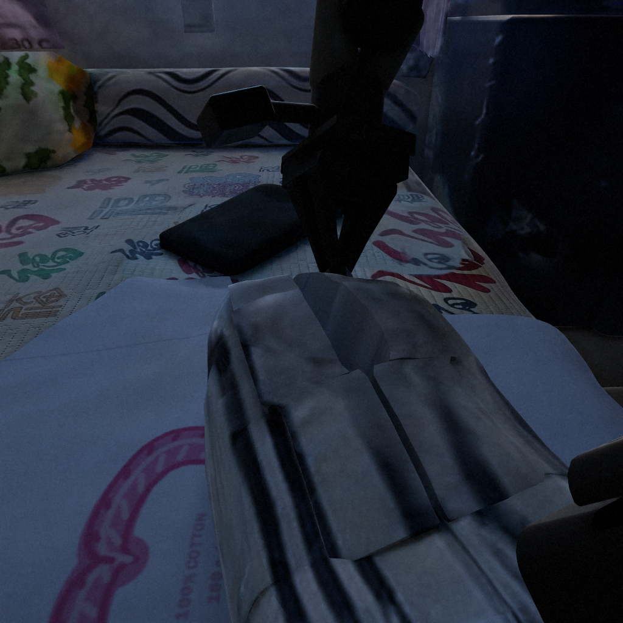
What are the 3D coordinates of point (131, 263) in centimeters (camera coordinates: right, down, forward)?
(-24.5, -6.5, 63.2)

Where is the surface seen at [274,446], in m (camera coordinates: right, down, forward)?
(-0.016, 0.058, 0.200)

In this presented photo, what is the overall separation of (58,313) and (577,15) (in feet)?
3.42

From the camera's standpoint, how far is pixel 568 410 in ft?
1.33

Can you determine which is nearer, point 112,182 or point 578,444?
point 578,444

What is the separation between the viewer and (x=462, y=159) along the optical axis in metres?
1.13

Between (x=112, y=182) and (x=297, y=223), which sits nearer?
(x=297, y=223)

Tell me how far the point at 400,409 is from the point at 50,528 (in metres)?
0.26

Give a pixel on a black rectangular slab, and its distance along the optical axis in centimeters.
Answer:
(271, 215), 72.4 centimeters

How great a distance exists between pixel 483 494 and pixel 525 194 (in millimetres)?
1038

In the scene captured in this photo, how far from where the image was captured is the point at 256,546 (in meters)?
0.17

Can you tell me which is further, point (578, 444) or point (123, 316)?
point (123, 316)

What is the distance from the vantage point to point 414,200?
0.88 meters

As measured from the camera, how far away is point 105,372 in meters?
0.44

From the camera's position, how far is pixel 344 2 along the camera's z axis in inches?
12.37

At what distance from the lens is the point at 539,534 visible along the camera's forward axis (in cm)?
7.0

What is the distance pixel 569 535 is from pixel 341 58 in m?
0.34

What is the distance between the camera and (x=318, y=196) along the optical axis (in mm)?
327
